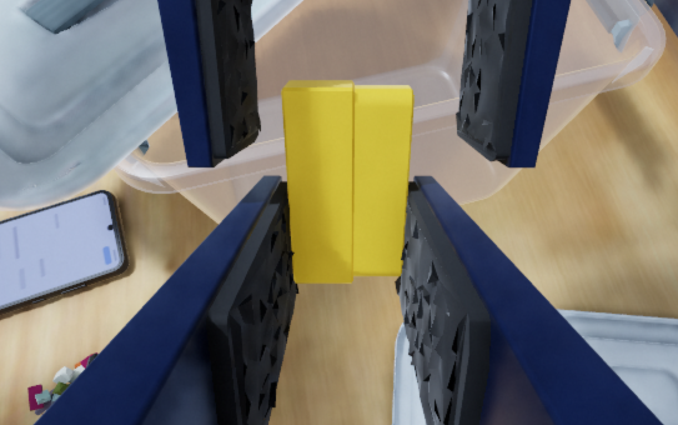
The range from the camera to the yellow brick at (339,226) is 8.1 centimeters.
The picture puts the point at (388,394) at a depth of 31.2 centimeters.
The point at (145,289) sits 35.1 centimeters from the camera.
The depth of the point at (649,256) is 35.7 centimeters.
